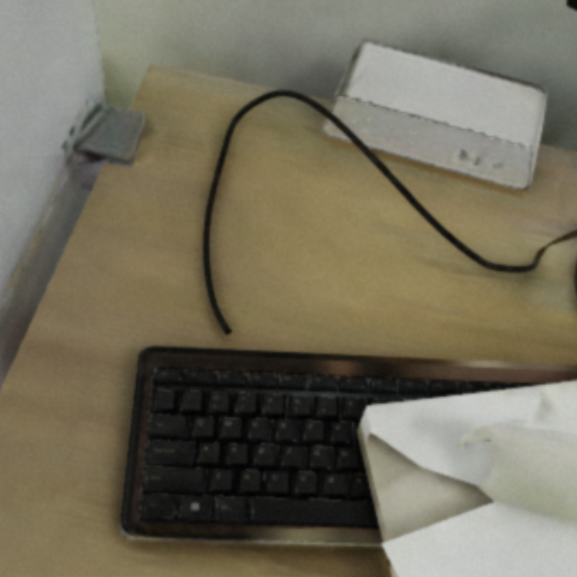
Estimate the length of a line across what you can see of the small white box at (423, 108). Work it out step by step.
Physical size ≈ 17.8 cm
Endpoints: (339, 85), (540, 140)
Size in pixels = sqrt((540 - 339)^2 + (140 - 85)^2) = 208 px
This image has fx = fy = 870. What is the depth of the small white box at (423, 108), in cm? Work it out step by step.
Depth = focal length * physical size / size in pixels = 870 * 17.8 / 208 = 74.5 cm
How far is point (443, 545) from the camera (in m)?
0.524
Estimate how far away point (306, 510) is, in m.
0.572
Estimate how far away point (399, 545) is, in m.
0.520
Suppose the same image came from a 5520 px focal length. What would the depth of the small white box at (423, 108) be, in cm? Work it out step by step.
Depth = focal length * physical size / size in pixels = 5520 * 17.8 / 208 = 472.4 cm
